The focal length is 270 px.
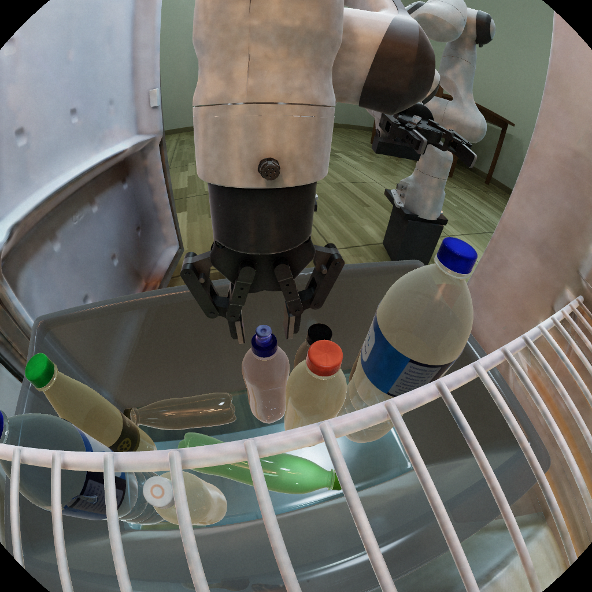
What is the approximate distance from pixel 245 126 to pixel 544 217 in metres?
0.252

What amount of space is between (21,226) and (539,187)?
0.553m

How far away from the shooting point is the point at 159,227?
65.5 cm

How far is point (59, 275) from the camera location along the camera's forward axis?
290mm

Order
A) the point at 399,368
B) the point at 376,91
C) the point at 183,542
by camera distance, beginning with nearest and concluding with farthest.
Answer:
the point at 183,542 < the point at 376,91 < the point at 399,368

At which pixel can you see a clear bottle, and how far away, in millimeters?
(207, 410), 346 millimeters

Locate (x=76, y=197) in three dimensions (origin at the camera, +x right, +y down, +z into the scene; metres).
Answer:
(-0.365, -0.164, 0.312)

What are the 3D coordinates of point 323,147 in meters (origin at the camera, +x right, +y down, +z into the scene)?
(0.016, -0.084, 0.134)

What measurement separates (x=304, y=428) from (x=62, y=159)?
1.541ft

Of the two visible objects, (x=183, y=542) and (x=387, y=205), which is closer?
(x=183, y=542)

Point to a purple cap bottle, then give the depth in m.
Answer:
(271, 387), 0.292 m

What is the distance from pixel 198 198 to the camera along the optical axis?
3.927 feet

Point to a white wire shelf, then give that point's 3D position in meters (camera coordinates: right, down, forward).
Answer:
[343,426], at (0.014, 0.037, 0.069)

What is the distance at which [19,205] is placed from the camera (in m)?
0.188

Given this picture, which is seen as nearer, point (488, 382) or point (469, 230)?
point (488, 382)

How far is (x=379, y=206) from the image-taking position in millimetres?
1247

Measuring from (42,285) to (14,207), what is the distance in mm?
119

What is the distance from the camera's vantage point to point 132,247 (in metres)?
0.520

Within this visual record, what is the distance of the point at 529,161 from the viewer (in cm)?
15.6

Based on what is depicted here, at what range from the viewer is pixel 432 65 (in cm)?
13.3
